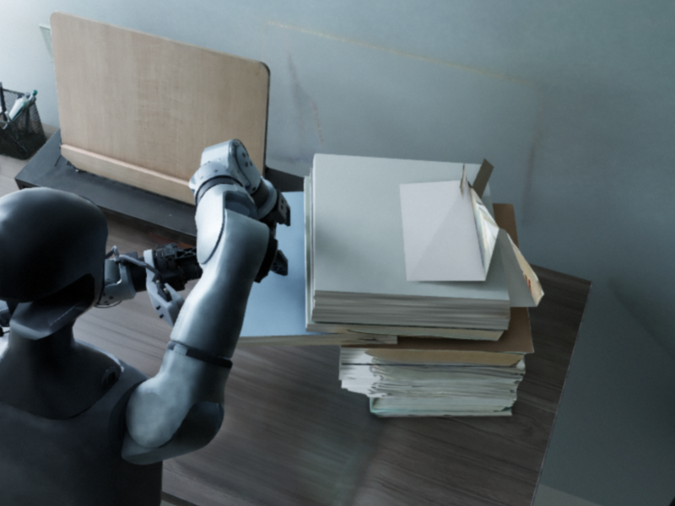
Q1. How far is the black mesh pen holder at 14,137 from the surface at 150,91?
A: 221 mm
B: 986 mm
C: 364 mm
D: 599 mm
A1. C

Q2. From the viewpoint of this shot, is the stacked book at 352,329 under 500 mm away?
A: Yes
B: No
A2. B

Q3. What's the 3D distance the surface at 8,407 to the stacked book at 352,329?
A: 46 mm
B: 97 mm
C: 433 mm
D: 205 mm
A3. C

